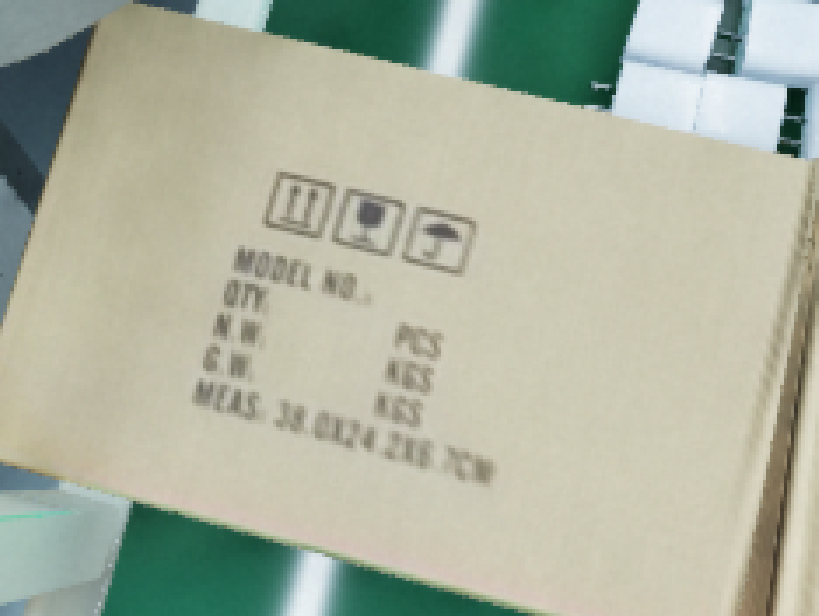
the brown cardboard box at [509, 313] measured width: 24 cm
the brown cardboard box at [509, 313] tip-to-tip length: 38 cm
